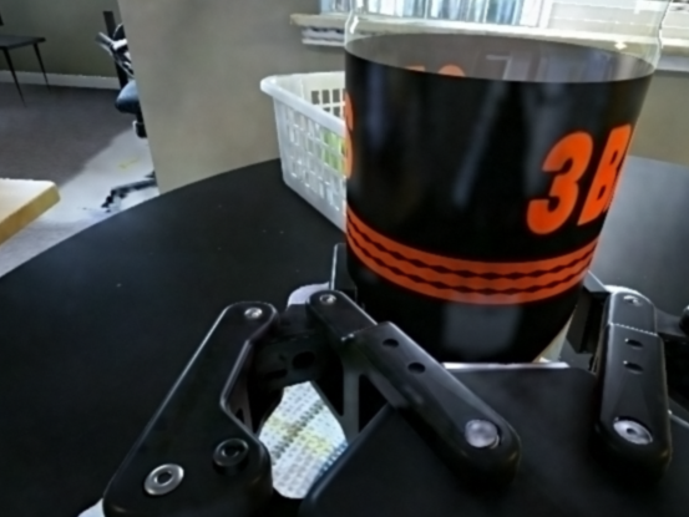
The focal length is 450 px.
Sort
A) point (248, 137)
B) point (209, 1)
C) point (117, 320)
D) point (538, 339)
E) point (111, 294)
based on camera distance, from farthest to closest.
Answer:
point (248, 137) > point (209, 1) > point (111, 294) > point (117, 320) > point (538, 339)

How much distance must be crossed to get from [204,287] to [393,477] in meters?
0.319

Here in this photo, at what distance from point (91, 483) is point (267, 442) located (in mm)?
84

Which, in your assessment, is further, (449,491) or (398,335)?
(398,335)

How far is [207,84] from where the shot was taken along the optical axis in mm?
959

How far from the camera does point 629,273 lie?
1.296ft

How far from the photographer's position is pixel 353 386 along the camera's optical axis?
0.325ft

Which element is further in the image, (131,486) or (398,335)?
(398,335)

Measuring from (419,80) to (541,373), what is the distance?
0.066 m

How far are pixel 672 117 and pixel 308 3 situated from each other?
0.831m

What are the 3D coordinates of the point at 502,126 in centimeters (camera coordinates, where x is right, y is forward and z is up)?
(3.0, 8.2, 2.5)

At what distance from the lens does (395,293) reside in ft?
0.374

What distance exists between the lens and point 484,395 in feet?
0.287

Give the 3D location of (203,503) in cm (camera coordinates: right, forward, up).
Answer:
(-2.0, 6.8, -3.5)

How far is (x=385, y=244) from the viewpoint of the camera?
109 mm

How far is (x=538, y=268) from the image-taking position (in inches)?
3.93

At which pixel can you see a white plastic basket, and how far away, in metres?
[309,122], 0.535 metres

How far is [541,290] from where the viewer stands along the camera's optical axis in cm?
10.4
